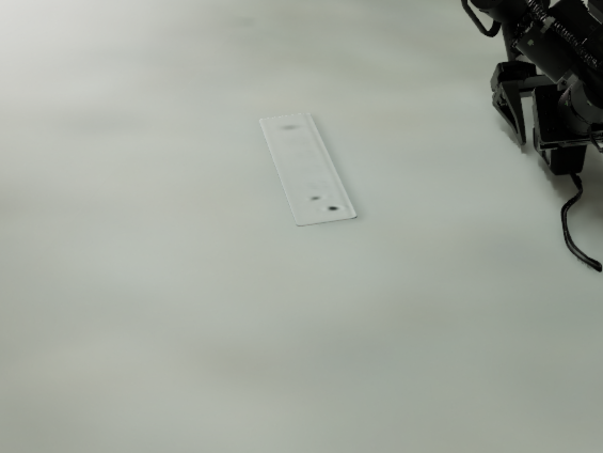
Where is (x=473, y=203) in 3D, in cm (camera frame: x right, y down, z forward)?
(20.4, -2.7, 136.7)

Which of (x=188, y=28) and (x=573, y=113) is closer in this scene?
(x=573, y=113)

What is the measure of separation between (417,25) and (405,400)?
0.93 metres

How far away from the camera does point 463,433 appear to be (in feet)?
3.36

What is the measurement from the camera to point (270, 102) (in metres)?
1.65

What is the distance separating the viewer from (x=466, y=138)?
1.51 m

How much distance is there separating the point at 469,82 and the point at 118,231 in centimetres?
58.5

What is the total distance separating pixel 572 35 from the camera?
115.9 centimetres

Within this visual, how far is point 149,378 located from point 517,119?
60.4cm

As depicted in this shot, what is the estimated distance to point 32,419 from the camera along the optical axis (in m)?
1.07

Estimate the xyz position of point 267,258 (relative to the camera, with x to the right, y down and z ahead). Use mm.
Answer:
(-38, 36, 1292)

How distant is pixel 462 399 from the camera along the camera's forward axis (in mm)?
1063

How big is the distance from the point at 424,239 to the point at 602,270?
0.655ft

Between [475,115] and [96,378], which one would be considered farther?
[475,115]

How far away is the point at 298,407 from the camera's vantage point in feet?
3.50

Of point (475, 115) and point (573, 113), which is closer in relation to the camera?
point (573, 113)

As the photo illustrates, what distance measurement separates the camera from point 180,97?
5.502 ft
